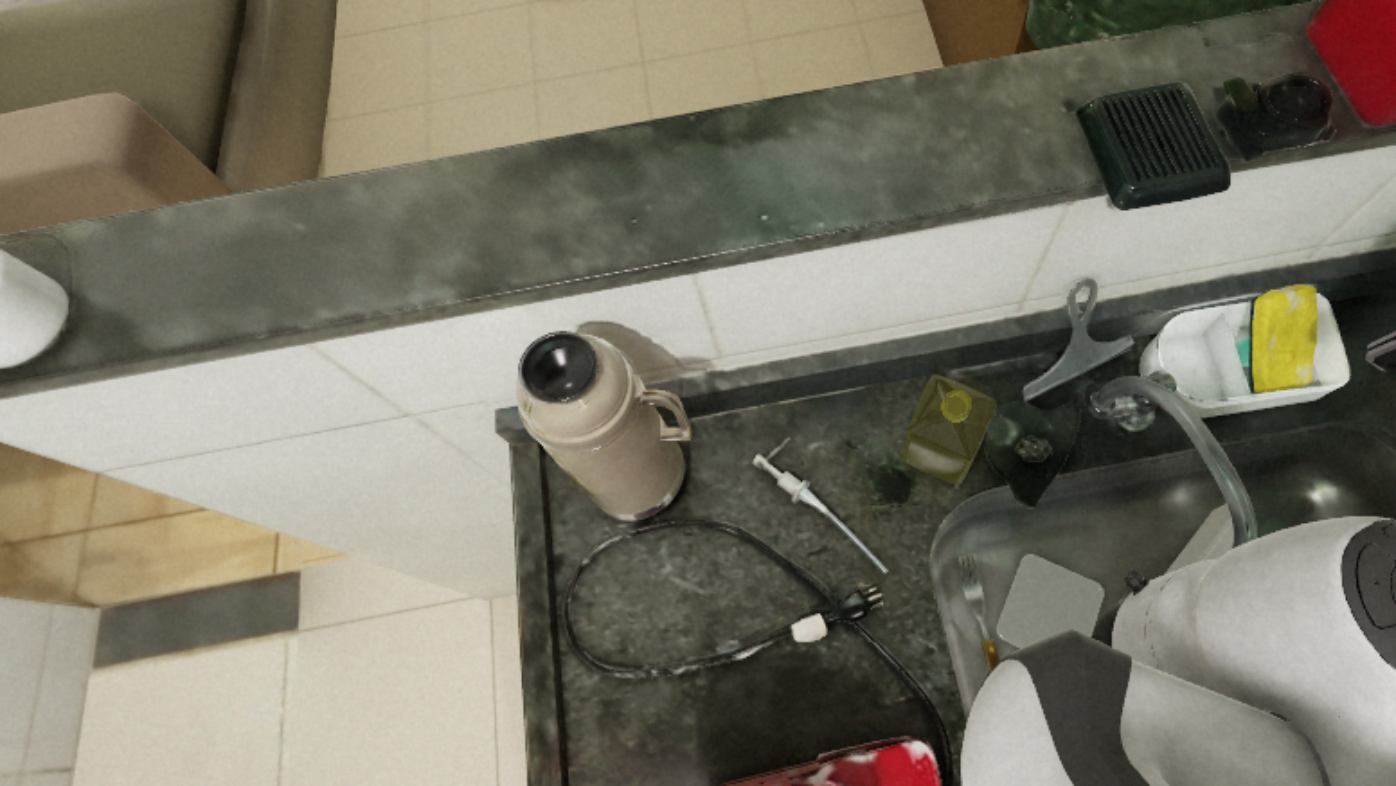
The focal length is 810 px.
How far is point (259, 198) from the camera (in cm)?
67.4
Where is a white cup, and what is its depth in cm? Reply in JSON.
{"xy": [9, 328], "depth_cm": 59.4}
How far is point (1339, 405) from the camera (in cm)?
87.1
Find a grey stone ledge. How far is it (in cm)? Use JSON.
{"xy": [531, 240], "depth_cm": 64.6}
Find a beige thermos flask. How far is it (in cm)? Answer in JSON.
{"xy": [598, 452], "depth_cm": 64.6}
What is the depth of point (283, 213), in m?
0.667
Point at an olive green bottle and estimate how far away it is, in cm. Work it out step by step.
Position in the image: (934, 448)
Edge pixels: (913, 415), (982, 444)
Size in pixels = sqrt((982 - 913)^2 + (444 - 415)^2) = 75 px
Actual size: about 7.1 cm
Depth = focal length * actual size / size in pixels = 810 * 7.1 / 75 = 76.7 cm
